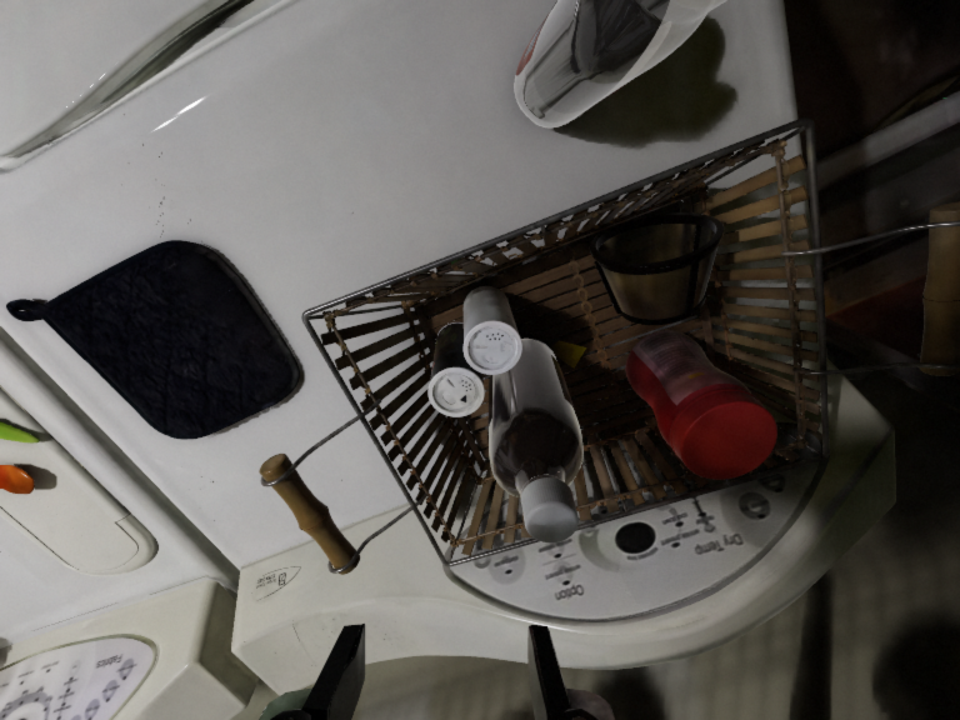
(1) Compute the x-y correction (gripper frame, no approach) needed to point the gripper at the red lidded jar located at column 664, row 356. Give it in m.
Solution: Right by 0.162 metres; up by 0.096 metres.
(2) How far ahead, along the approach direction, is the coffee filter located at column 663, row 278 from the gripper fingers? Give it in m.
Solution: 0.137 metres.
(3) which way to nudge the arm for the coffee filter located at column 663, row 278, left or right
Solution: Right.
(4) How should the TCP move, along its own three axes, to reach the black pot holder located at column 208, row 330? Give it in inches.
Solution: Left by 8.7 inches; up by 4.6 inches; forward by 8.8 inches.
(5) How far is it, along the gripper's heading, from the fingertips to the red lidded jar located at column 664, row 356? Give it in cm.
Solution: 20.5 centimetres.
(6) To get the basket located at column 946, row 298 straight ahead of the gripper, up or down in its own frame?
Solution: Up.
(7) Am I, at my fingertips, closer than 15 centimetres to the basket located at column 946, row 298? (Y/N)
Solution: N.
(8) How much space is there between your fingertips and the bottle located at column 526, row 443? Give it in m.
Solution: 0.130 metres.
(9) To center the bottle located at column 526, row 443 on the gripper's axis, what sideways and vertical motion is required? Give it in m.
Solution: Right by 0.040 metres; up by 0.046 metres.
